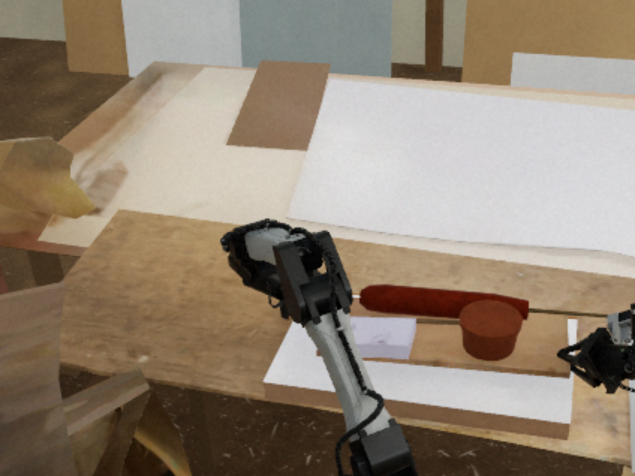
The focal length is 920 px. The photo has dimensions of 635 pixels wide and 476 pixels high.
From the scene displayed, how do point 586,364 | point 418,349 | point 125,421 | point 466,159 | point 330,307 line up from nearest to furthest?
point 330,307 → point 586,364 → point 418,349 → point 125,421 → point 466,159

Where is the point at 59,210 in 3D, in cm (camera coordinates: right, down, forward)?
(-62.5, -6.6, 224.5)

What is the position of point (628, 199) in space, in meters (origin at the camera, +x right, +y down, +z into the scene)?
(0.816, -0.100, 2.412)

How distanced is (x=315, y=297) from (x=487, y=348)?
363mm

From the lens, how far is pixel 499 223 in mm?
2359

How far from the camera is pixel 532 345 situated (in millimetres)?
1632

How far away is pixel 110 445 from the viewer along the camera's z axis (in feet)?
6.096

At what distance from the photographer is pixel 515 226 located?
7.670 ft

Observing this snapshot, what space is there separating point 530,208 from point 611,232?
0.233 meters

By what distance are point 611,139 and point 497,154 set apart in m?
0.354

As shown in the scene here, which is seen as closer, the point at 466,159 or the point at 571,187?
the point at 571,187

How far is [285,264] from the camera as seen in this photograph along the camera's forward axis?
1.399 metres

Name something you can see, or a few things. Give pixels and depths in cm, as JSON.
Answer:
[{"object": "large white sheet", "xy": [463, 169], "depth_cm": 262.9}, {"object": "red handled screwdriver", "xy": [391, 300], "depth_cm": 169.4}]

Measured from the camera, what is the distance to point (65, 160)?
2328 millimetres

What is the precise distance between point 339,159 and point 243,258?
1.151 m

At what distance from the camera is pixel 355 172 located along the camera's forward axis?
264.7cm

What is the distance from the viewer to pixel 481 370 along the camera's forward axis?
159.5 cm

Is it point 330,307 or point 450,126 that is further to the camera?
point 450,126
